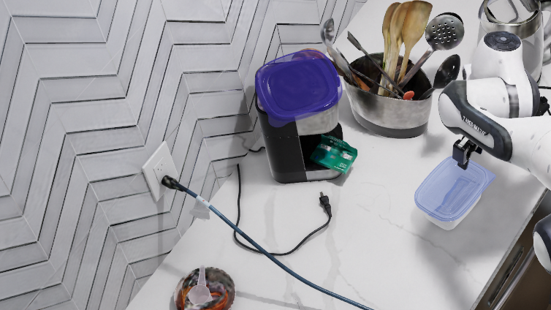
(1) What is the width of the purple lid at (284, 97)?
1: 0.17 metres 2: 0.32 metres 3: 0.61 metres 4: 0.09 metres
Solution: 1: 0.17 metres
